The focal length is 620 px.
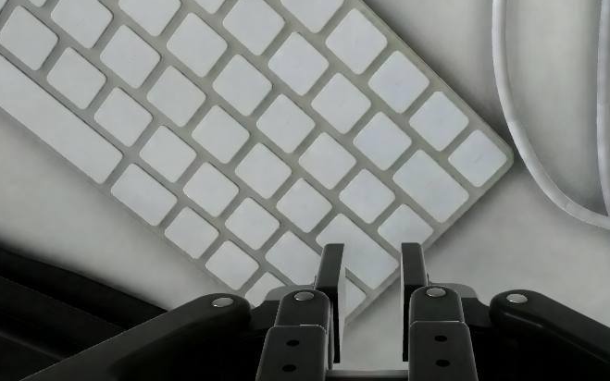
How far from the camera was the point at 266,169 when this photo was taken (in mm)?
223

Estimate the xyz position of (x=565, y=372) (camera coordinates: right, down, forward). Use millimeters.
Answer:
(57, 40, 129)

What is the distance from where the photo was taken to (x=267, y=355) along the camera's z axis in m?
0.113

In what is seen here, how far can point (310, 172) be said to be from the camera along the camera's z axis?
8.71 inches

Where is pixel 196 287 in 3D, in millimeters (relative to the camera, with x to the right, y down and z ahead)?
(-41, 38, 248)

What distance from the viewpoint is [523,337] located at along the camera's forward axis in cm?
13.1

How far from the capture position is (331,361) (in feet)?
0.491

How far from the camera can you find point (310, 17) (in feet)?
0.674

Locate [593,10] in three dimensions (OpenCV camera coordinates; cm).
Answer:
(9.9, -6.1, 20.6)

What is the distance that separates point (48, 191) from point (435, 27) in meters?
0.153

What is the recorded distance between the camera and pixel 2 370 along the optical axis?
206 millimetres

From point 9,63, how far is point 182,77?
0.190ft

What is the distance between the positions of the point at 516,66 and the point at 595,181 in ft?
0.175

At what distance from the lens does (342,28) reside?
0.205m

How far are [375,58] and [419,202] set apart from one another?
5.2 cm

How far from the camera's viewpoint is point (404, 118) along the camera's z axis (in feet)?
0.694

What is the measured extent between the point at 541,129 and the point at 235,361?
141 millimetres
